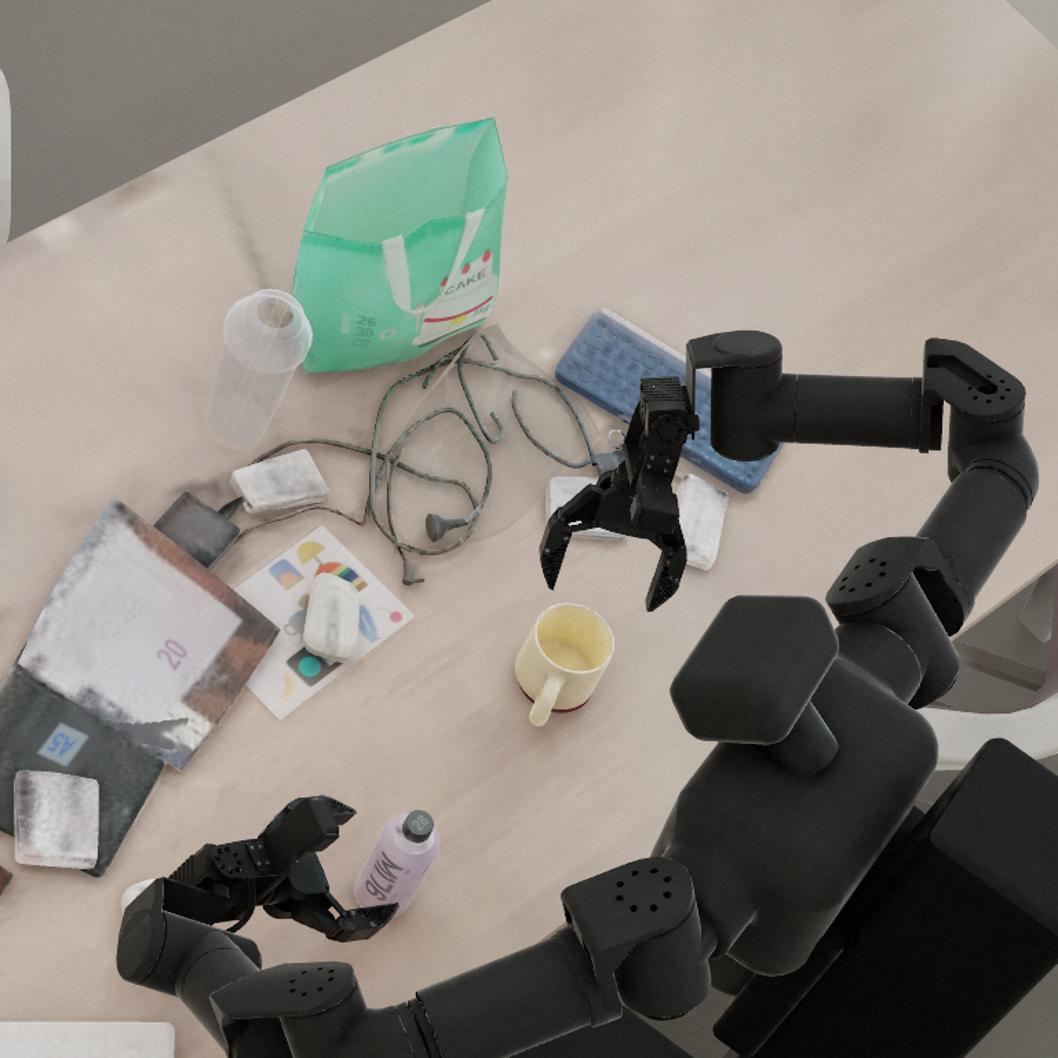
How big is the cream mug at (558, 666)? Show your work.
True size ≈ 14.7 cm
Edge pixels: (530, 721), (589, 608)
Apparent size = √((589 - 530)² + (721 - 608)²) = 127 px
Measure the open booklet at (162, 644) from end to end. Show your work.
True size ≈ 23.1 cm
Edge pixels: (60, 577), (238, 695)
Apparent size = √((238 - 60)² + (695 - 577)²) = 214 px
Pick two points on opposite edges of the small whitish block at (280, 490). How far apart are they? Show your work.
True size ≈ 6.0 cm
Edge pixels: (271, 459), (286, 508)
Apparent size = √((286 - 271)² + (508 - 459)²) = 51 px
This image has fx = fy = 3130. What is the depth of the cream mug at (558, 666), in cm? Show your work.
Distance = focal length × true size / apparent size = 3130 × 14.7 / 127 = 362.3 cm
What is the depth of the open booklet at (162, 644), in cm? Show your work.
Distance = focal length × true size / apparent size = 3130 × 23.1 / 214 = 337.9 cm
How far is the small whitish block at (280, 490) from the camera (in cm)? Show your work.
Distance = focal length × true size / apparent size = 3130 × 6.0 / 51 = 368.2 cm
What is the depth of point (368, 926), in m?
3.17
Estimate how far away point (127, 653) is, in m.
3.38
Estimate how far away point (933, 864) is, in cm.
277.6
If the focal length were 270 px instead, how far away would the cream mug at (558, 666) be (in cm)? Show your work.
Distance = focal length × true size / apparent size = 270 × 14.7 / 127 = 31.3 cm
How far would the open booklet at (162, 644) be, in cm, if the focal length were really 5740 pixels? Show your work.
Distance = focal length × true size / apparent size = 5740 × 23.1 / 214 = 619.6 cm
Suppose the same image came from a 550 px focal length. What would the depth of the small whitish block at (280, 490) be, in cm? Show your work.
Distance = focal length × true size / apparent size = 550 × 6.0 / 51 = 64.7 cm
